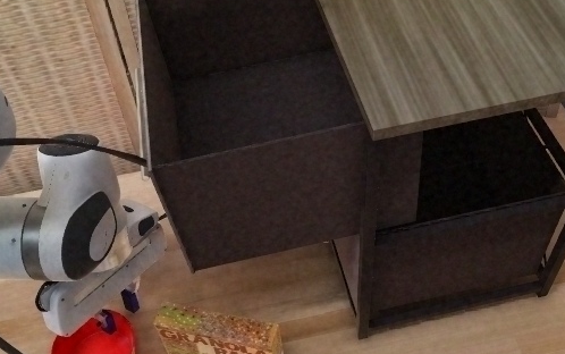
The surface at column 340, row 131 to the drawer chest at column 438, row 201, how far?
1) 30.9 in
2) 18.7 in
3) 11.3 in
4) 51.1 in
2
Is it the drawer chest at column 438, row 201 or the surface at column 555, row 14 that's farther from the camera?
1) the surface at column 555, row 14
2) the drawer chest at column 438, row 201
2
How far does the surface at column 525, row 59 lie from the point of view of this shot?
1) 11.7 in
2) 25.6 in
2
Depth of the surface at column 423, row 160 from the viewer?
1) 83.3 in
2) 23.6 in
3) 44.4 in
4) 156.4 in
3
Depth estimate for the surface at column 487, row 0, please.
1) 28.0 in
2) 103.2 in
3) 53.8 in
1
